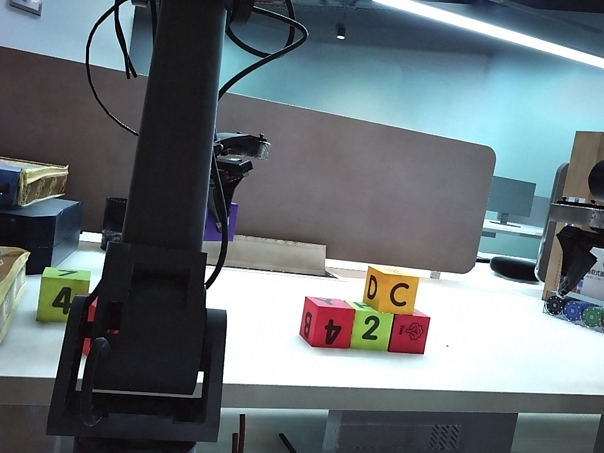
Prompt: Next: the green letter block at <369, 332> or the hatch cover at <307, 258>, which is closer to the camera?
A) the hatch cover
B) the green letter block
Response: B)

Prompt: Does the black pouch at <511, 266> fall at a range of less than 370 centimetres from the camera?
A) Yes
B) No
Response: A)

Prompt: How far is the red letter block at <332, 314> from where the picture was taken?
A) 40.4 centimetres
B) 23.7 centimetres
C) 69.1 centimetres
Response: C)

Prompt: How much distance separates the camera from point <238, 382>?
A) 27.3 centimetres
B) 107.3 centimetres
C) 54.1 centimetres
Response: C)

Prompt: How far does the camera sit from the yellow block at <386, 298>?
A) 71.1 centimetres
B) 314.0 centimetres
C) 191.3 centimetres
D) 116.6 centimetres
Response: A)

Prompt: does point <223, 426> sit closer to the lens than point <215, 232> does
A) Yes
B) No
Response: B)

Prompt: What's the extra depth of point <345, 145> beyond point <90, 312>?
A) 37.3 centimetres
B) 9.5 centimetres
C) 73.9 centimetres
D) 18.8 centimetres
Response: C)

Prompt: How much is the distance from the black pouch at <511, 266> to the red letter block at <332, 314>?
A) 172.2 centimetres
B) 106.9 centimetres
Response: B)

